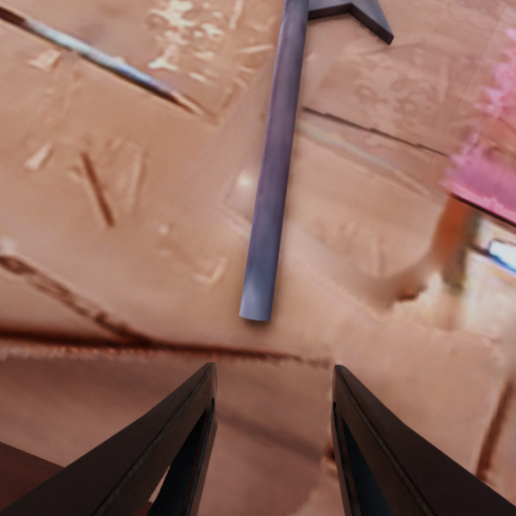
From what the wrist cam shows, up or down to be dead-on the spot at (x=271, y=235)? up
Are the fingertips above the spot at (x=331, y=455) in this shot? yes
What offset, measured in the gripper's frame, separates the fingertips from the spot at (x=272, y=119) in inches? left 0, up 4 and forward 4
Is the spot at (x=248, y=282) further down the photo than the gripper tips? no
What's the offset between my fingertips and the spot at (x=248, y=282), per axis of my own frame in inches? left 1, up 1 and forward 2
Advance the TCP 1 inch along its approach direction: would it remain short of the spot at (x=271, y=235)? yes
